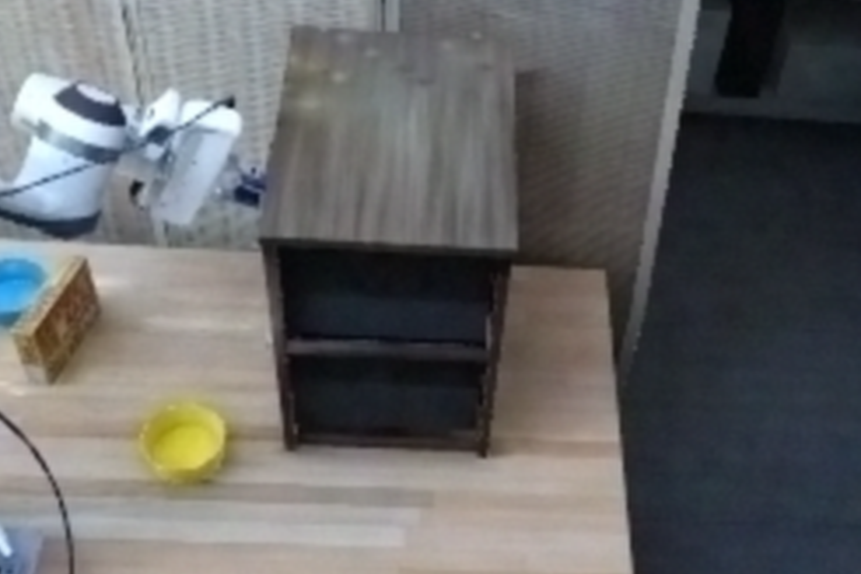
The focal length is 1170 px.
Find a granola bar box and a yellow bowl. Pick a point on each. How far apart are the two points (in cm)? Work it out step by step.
Granola bar box: at (68, 288), depth ≈ 174.5 cm
Yellow bowl: at (187, 428), depth ≈ 174.2 cm
Difference across the image ≈ 27.4 cm
Depth difference = 174.5 − 174.2 = 0.3 cm
Distance = √(difference across the image² + depth difference²) = √(27.4² + 0.3²) = 27.4 cm
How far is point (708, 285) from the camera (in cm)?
315.5
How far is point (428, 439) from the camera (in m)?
1.750
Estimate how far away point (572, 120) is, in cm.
182.3
